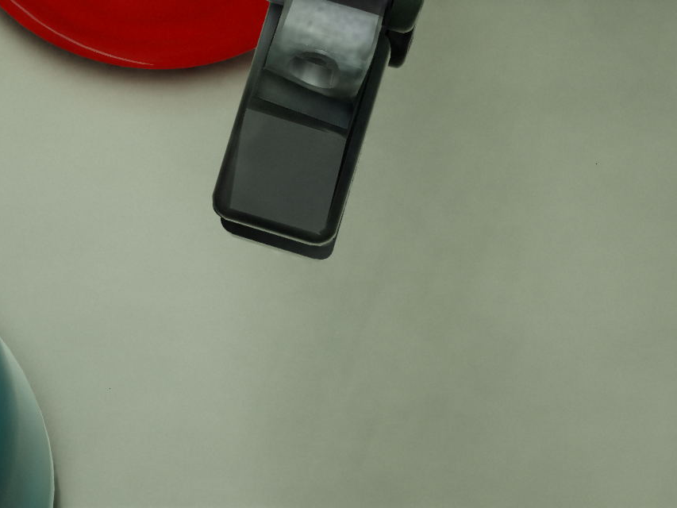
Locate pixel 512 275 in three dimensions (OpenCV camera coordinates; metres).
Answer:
(0.041, 0.005, 0.533)

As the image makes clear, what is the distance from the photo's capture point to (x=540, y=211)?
0.54 metres

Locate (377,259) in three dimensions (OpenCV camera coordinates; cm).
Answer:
(0.9, 0.1, 53.1)

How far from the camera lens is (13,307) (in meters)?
0.51

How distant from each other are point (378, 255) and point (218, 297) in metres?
0.04

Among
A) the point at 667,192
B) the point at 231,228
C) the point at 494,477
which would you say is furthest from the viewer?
the point at 667,192

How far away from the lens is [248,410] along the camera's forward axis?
508 millimetres

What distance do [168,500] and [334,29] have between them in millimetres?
163

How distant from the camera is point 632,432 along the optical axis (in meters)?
0.52

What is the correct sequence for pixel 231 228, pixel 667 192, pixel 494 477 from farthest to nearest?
pixel 667 192
pixel 494 477
pixel 231 228

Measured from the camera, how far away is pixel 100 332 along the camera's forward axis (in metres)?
0.51

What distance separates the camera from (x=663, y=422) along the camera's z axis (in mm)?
519

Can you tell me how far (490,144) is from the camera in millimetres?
551

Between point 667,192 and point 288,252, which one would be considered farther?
point 667,192

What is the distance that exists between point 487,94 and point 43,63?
0.11 metres

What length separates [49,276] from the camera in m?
0.52

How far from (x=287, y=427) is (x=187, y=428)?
0.02 m

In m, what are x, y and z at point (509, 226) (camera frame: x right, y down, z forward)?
(0.041, -0.007, 0.540)

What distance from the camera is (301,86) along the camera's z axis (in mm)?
382

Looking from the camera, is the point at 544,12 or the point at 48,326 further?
the point at 544,12

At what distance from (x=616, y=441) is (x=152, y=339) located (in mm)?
109

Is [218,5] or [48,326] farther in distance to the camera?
[218,5]

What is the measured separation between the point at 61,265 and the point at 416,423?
90mm
